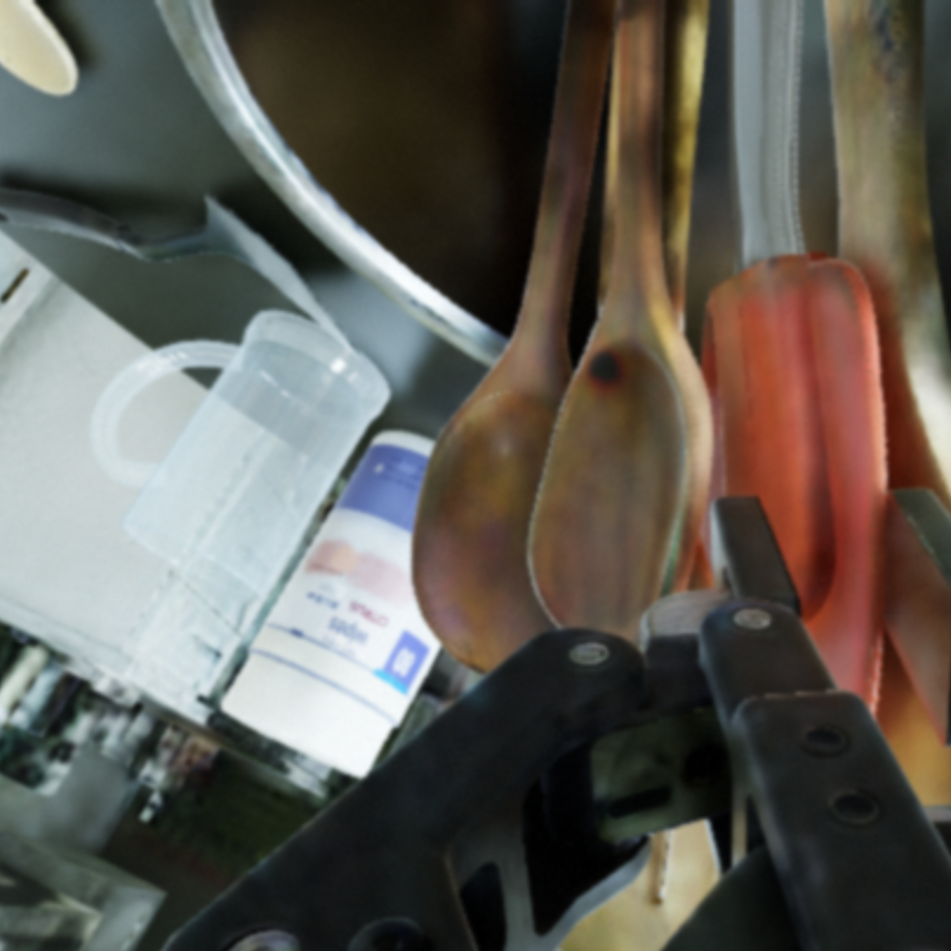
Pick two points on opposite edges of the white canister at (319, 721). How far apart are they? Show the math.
Physical size ~ 10.0 cm
Endpoints: (235, 679), (378, 751)
Apparent size = sqrt((378 - 235)**2 + (751 - 679)**2) = 160 px
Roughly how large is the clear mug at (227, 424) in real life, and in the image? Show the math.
Physical size ~ 16.8 cm
Endpoints: (148, 550), (297, 315)
Apparent size = sqrt((297 - 148)**2 + (550 - 315)**2) = 278 px
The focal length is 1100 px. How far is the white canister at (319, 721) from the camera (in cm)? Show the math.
Distance = focal length * physical size / apparent size = 1100 * 10.0 / 160 = 68.8 cm
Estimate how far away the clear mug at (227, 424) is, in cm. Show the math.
Distance = focal length * physical size / apparent size = 1100 * 16.8 / 278 = 66.5 cm
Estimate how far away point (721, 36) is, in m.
0.257
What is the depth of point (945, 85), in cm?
23.8
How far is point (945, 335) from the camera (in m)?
0.175
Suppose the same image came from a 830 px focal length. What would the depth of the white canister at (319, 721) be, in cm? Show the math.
Distance = focal length * physical size / apparent size = 830 * 10.0 / 160 = 51.9 cm
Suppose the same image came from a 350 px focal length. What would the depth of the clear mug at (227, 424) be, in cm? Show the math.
Distance = focal length * physical size / apparent size = 350 * 16.8 / 278 = 21.2 cm
